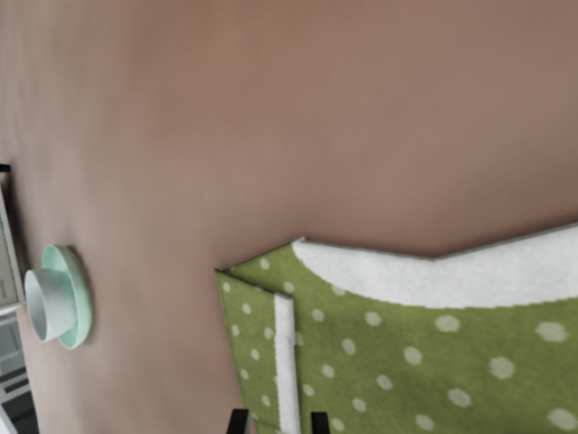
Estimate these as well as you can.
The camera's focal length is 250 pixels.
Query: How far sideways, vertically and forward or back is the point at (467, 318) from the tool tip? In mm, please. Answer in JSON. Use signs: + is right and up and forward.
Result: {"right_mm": 89, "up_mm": 40, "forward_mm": 20}
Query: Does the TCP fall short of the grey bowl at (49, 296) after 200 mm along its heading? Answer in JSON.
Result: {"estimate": true}
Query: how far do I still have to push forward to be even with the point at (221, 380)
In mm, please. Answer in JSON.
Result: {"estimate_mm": 116}
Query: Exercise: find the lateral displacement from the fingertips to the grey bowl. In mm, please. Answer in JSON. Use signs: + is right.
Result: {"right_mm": -359}
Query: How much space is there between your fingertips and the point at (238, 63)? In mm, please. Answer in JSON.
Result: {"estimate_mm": 224}
